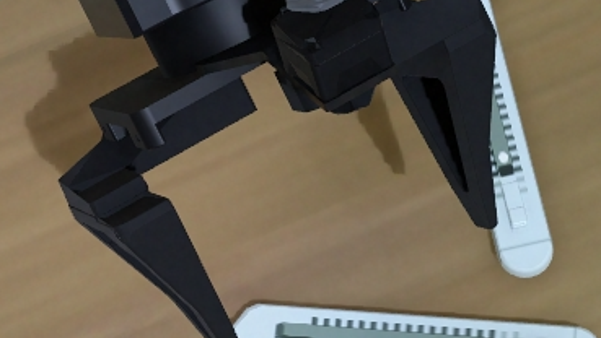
Between point (96, 153) and the white utility knife at (354, 330), what's the distance? No need to be exact.
7 inches
What depth would a depth sensor at the camera report for the white utility knife at (354, 330)? No need to be exact.
32 inches
From where this photo was taken, how far away is point (401, 28)? No need to be exact.
26 inches
How far off is point (122, 20) from whoever took this picture? No need to be exact.
25 inches
